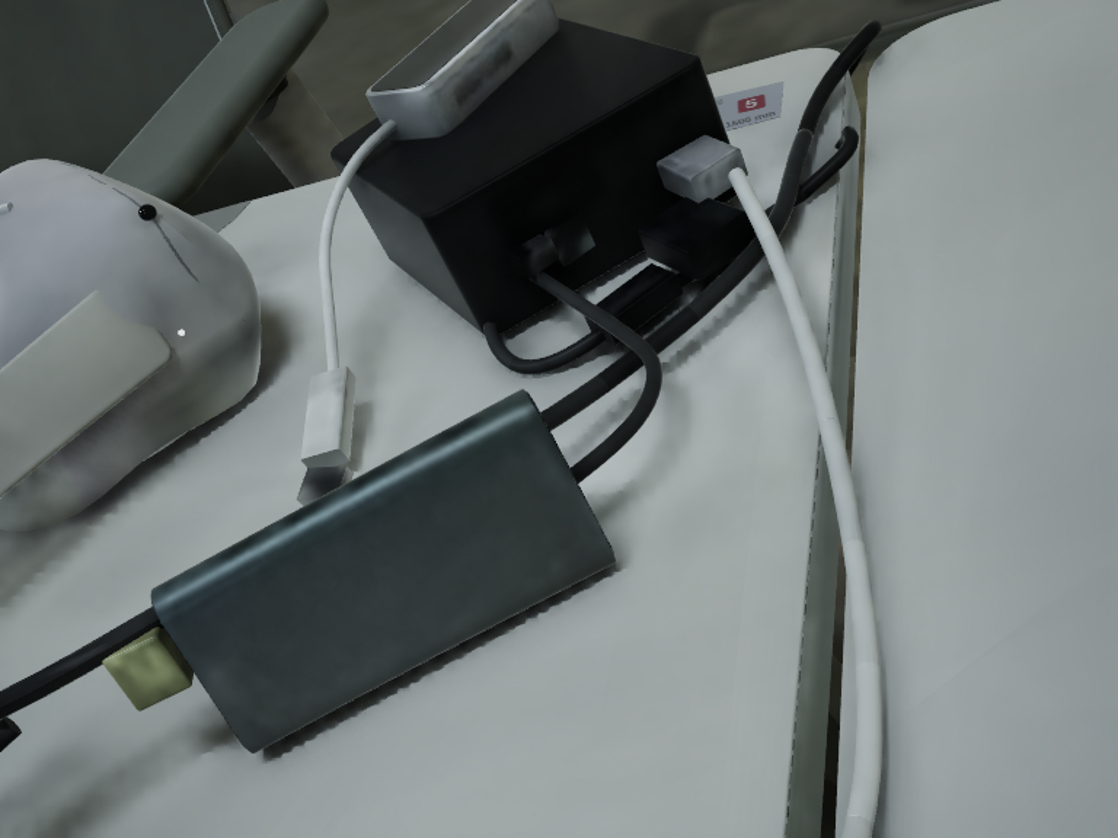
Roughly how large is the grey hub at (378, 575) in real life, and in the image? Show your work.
Physical span ~ 12.1 cm
Opposite edges: (134, 705), (573, 473)
Span in the image = sqrt((573 - 134)**2 + (705 - 473)**2) = 497 px
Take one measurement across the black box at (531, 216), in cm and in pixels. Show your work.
Physical span ~ 12.0 cm
Opposite edges: (428, 289), (712, 91)
Span in the image = sqrt((712 - 428)**2 + (289 - 91)**2) = 346 px
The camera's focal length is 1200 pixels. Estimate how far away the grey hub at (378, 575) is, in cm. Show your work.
Depth = focal length * physical span / span in the image = 1200 * 12.1 / 497 = 29.2 cm
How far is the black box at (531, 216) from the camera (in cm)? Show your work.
Depth = focal length * physical span / span in the image = 1200 * 12.0 / 346 = 41.6 cm
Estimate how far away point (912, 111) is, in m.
0.421
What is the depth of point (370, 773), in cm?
28.9
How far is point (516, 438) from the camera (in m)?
0.290
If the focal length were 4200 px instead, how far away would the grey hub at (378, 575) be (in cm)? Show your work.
Depth = focal length * physical span / span in the image = 4200 * 12.1 / 497 = 102.3 cm
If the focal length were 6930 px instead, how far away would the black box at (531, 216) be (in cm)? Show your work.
Depth = focal length * physical span / span in the image = 6930 * 12.0 / 346 = 240.3 cm
